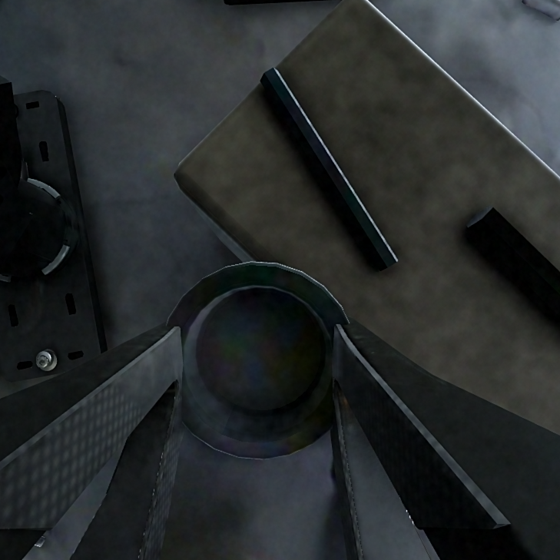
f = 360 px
### Find which of the round grey container at (254, 406) and the dark hexagonal bar at (488, 226) lies farther from the camera.
A. the round grey container
B. the dark hexagonal bar
B

### Find the distance between the thin hexagonal rod at (308, 139) and the spot at (242, 114).
A. 14 mm
B. 29 mm
C. 63 mm
B

### Given 300 mm, is the spot at (374, 256) nearer the camera than that?
A. Yes
B. No
A

### If I'm looking through this camera, how far away is the thin hexagonal rod at (308, 139)?
A. 212 mm
B. 336 mm
C. 84 mm
D. 134 mm
D

### Is the spot at (521, 409) set back farther from the camera than the spot at (170, 472)?
A. No
B. Yes
B

### Quick one: depth of the spot at (228, 137)?
A. 140 mm
B. 51 mm
C. 85 mm
D. 233 mm
A

### Work out how far the spot at (38, 315) is from the camera's viewpoint.
A. 172 mm
B. 246 mm
B

